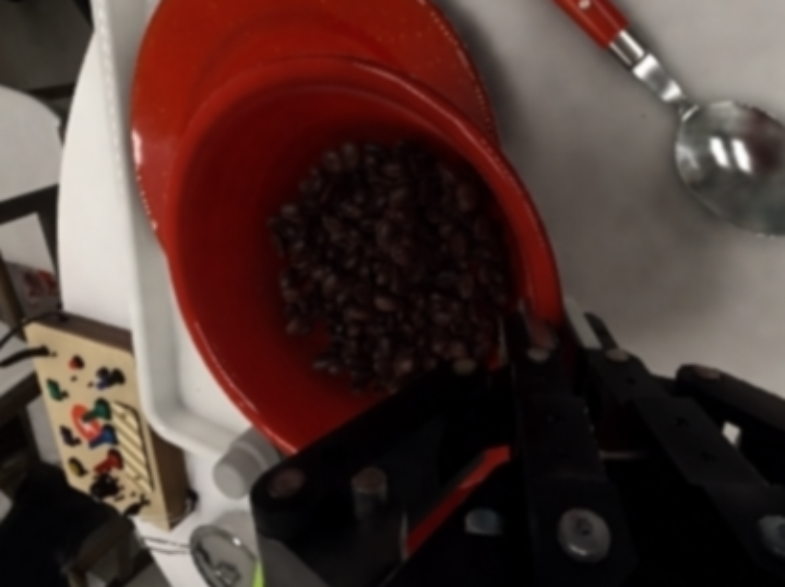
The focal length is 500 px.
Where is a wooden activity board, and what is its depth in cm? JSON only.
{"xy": [104, 380], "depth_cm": 41.3}
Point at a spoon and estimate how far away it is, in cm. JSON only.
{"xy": [716, 160], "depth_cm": 21.8}
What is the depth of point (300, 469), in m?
0.085
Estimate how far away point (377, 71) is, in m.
0.143
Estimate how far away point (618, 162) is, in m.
0.237
